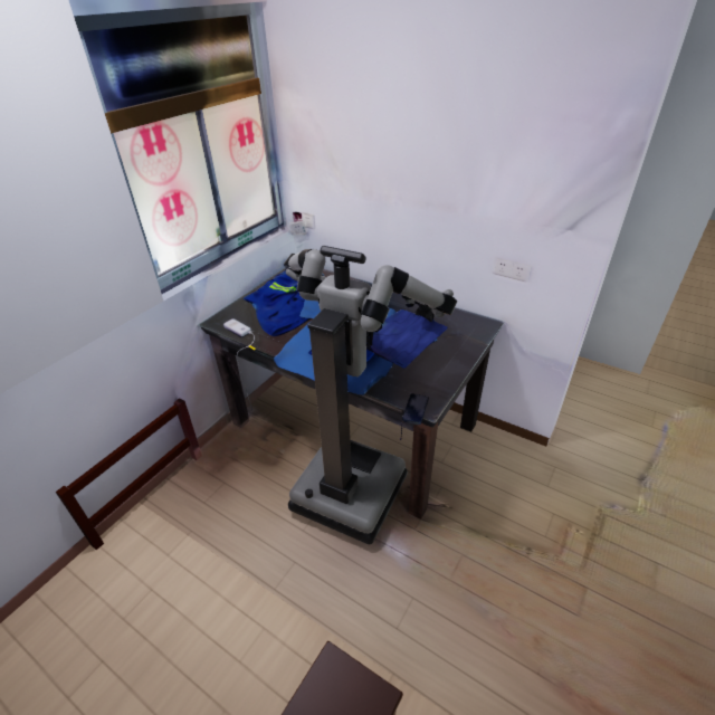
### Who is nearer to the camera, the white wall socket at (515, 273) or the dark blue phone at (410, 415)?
The dark blue phone

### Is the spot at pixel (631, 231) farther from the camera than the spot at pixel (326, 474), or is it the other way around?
The spot at pixel (631, 231)

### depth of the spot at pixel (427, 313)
2.25 m

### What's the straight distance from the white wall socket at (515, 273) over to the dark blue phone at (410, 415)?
0.94 m

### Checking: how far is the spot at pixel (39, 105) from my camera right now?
1.67 m

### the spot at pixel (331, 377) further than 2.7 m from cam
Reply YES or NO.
NO

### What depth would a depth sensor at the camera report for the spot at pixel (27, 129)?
1.66 m

